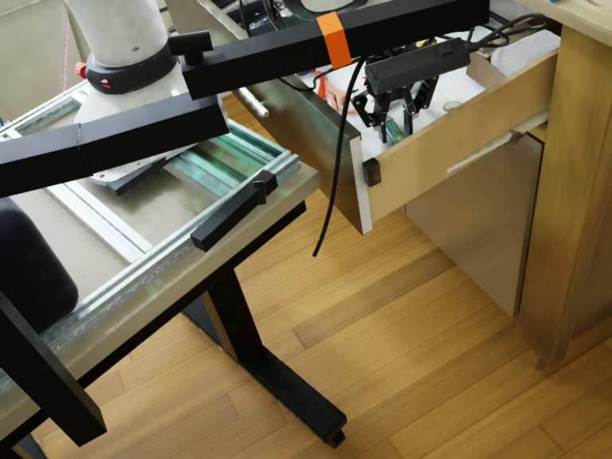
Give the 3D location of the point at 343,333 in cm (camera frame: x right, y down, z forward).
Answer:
(9.3, 26.1, 153.6)

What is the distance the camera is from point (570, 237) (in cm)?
104.7

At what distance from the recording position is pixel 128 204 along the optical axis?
91.9cm

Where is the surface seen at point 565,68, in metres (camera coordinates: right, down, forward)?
(0.372, -0.231, 0.879)

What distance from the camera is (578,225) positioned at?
101.4cm

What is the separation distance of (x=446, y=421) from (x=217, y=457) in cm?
51.3

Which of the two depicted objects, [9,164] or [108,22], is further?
[108,22]

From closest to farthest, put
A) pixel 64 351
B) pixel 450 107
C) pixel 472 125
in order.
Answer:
pixel 64 351 < pixel 472 125 < pixel 450 107

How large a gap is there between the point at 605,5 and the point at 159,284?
2.235 feet

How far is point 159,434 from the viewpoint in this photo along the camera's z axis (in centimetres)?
142.5

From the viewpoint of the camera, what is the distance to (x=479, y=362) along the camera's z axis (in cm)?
141.9

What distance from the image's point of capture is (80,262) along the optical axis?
0.849 m

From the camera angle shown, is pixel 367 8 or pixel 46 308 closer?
pixel 367 8

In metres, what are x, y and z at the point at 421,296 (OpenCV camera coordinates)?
(0.296, 0.173, 1.574)

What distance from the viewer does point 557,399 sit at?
1329 millimetres

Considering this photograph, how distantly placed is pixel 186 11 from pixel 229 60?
34.25 inches

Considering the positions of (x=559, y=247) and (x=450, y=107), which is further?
(x=559, y=247)

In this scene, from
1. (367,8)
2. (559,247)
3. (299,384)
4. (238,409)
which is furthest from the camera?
(238,409)

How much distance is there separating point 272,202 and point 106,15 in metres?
0.329

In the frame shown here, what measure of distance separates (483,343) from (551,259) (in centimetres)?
39.1

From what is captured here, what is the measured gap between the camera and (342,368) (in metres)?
1.467

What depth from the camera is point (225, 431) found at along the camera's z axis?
140.4 cm

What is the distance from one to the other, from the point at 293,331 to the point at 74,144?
116.6cm
